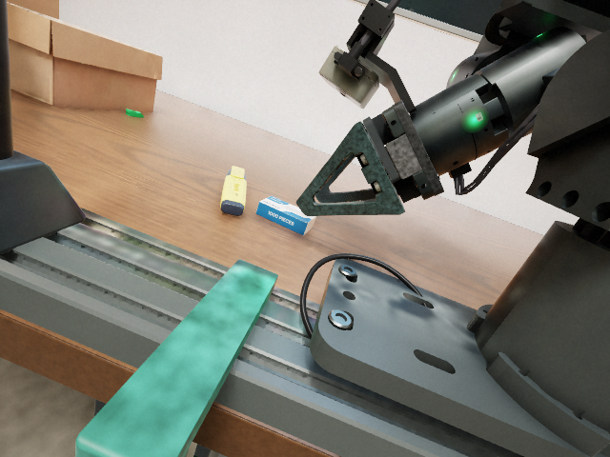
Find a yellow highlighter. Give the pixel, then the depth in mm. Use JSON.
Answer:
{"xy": [229, 198], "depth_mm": 269}

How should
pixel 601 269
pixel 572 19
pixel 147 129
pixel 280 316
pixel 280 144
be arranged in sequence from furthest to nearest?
pixel 280 144 → pixel 147 129 → pixel 572 19 → pixel 280 316 → pixel 601 269

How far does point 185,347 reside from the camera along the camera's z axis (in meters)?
0.098

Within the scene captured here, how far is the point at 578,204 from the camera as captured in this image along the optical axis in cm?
9.1

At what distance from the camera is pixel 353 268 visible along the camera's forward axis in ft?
0.489

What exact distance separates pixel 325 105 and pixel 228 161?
48.6cm

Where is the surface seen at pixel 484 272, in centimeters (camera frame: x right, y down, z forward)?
(22.2, 5.5, 36.4)

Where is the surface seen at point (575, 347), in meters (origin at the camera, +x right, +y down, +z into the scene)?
(0.086, 0.038, 0.094)

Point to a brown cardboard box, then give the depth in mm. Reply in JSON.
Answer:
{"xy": [126, 79], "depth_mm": 479}

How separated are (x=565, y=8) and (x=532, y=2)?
19 millimetres

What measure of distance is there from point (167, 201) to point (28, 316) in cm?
15.0

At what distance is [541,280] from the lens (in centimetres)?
10.6

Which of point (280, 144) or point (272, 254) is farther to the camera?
point (280, 144)

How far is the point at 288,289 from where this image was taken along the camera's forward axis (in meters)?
0.197

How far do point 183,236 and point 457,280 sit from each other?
0.898 ft

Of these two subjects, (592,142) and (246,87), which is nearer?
(592,142)

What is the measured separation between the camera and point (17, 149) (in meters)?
0.249

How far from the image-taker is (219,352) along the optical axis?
100 mm

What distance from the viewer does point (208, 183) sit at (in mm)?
325
